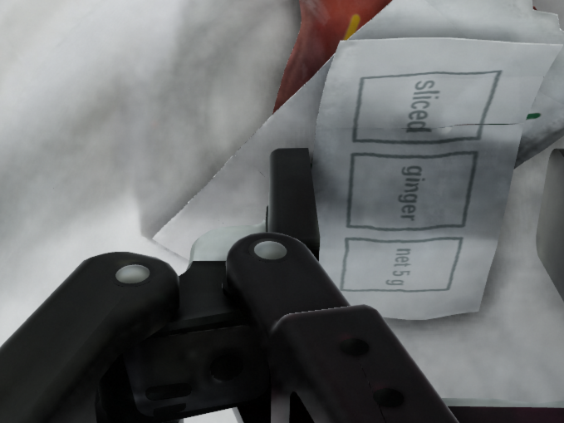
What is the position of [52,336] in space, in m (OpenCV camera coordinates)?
(-0.027, 0.015, 0.106)

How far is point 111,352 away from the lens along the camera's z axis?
0.108m

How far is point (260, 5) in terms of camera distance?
0.177 meters

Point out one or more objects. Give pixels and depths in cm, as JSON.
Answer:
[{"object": "sliced ginger packet", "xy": [449, 182], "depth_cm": 16.9}]

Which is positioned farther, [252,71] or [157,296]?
[252,71]

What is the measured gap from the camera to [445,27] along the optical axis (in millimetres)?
149

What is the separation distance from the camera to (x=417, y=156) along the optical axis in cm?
16.4

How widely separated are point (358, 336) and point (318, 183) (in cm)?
7.2

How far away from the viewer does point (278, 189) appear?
14.8 cm

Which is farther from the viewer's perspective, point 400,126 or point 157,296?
point 400,126

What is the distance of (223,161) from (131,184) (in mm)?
25

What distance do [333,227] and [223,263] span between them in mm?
47

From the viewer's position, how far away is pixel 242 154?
0.568 ft

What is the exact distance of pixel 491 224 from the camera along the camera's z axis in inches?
6.94

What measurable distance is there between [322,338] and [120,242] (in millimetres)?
91

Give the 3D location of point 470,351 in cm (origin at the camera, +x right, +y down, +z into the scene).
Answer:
(4.1, 3.1, 20.3)

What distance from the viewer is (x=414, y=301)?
0.634 ft

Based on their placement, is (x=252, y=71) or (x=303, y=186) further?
(x=252, y=71)
